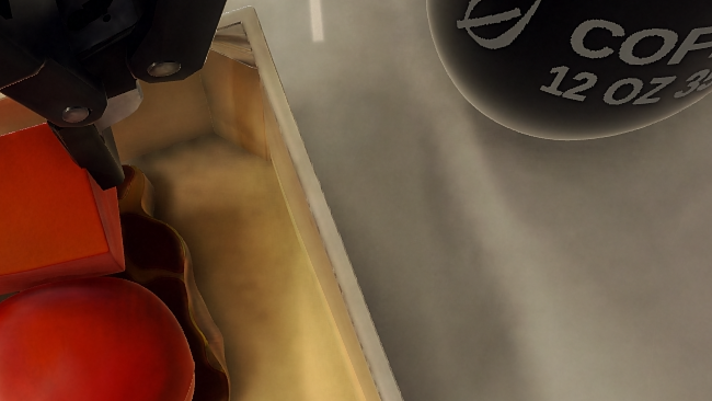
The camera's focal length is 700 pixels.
The red toy tomato at x=57, y=353 and the point at x=243, y=55 differ in depth, and the closer of them is the red toy tomato at x=57, y=353.
The estimated depth of the point at x=582, y=66 from the camera is 17.8cm.
Measured from the camera, the point at x=219, y=182 is 22.6cm away.
